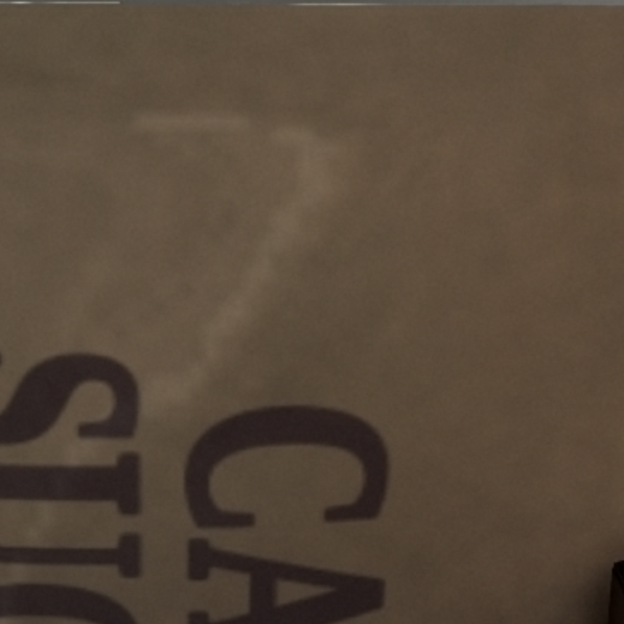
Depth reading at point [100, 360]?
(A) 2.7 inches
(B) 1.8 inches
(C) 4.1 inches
(A) 2.7 inches
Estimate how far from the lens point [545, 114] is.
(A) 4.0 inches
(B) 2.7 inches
(B) 2.7 inches
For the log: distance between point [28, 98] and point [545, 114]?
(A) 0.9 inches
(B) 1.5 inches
(A) 0.9 inches
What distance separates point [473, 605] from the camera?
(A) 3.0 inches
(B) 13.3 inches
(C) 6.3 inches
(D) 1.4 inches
(A) 3.0 inches
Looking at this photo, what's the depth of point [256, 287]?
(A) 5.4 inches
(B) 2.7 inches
(B) 2.7 inches
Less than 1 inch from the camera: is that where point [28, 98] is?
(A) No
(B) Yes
(A) No
